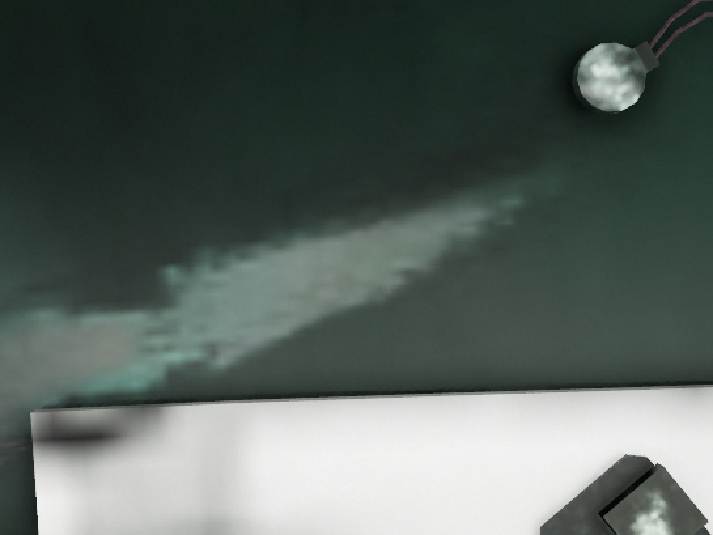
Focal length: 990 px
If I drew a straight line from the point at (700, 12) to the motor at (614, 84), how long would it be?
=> 15 millimeters
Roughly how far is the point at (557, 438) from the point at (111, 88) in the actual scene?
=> 64 millimeters
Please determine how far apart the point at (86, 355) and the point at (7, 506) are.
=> 19 millimeters
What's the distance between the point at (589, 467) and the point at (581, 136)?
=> 38 millimeters
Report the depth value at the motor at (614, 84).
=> 115 millimeters
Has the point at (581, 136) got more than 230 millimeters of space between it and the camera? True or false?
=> false
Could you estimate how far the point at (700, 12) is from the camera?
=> 119 millimeters
